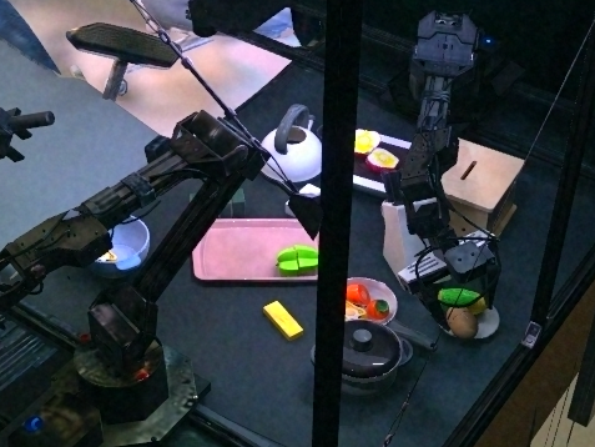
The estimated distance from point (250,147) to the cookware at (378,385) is 0.42 metres.
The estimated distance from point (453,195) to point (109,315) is 0.62 metres.
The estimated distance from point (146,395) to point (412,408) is 0.39 metres.
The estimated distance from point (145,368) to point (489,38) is 1.09 metres.
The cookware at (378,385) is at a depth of 1.65 metres.
